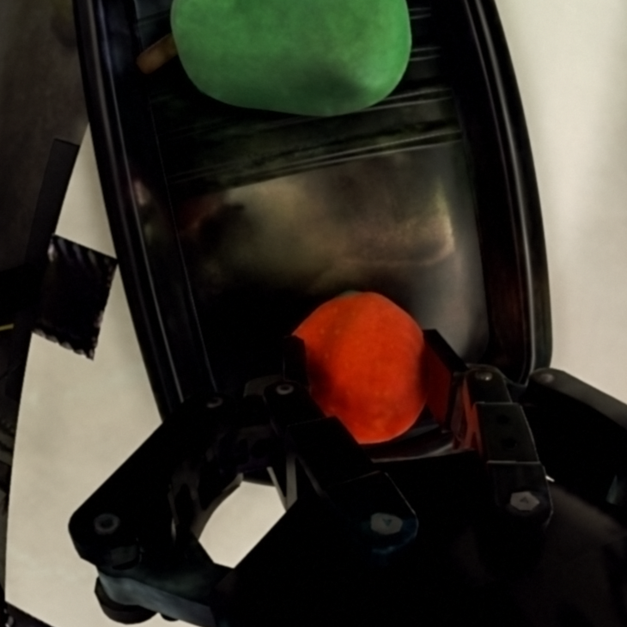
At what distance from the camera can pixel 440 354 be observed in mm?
149

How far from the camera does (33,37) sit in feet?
2.672

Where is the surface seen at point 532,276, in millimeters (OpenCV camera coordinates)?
(78, -11, 155)

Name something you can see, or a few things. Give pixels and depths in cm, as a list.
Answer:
- green pear plush [349,21]: 11.7 cm

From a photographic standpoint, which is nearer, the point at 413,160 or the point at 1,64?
the point at 413,160

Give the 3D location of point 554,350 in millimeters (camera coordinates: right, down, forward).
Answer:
(110, 19, 197)

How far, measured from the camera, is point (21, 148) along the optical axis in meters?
0.887

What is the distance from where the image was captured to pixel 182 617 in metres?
0.073

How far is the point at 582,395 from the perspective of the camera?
0.111 metres

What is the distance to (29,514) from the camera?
22.7cm

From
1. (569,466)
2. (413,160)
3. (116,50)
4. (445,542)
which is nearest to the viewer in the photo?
(445,542)

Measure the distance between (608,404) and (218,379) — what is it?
14.9 cm

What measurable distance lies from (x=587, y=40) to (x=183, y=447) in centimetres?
22.0

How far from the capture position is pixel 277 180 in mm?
175

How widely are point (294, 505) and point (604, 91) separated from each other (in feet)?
0.668

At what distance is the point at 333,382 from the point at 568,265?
12.1 centimetres

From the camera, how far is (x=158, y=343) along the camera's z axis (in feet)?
0.532

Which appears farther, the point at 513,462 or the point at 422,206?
the point at 422,206
